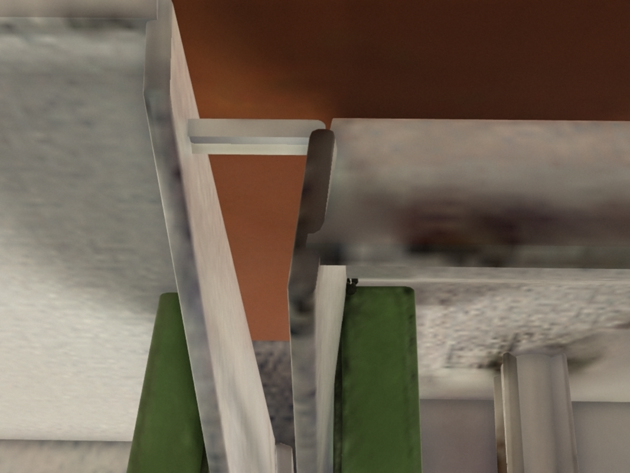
What depth would a depth sensor at the camera report for pixel <261, 457>? (in centimetres)
Answer: 10.6
How far away from the viewer does pixel <470, 320> sit? (in centimetres)
Answer: 11.3
Distance of pixel <385, 364> from the lens? (in centimetres)
Answer: 8.0
How far away from the viewer does pixel <253, 392> sit? (in centimetres)
Answer: 10.0
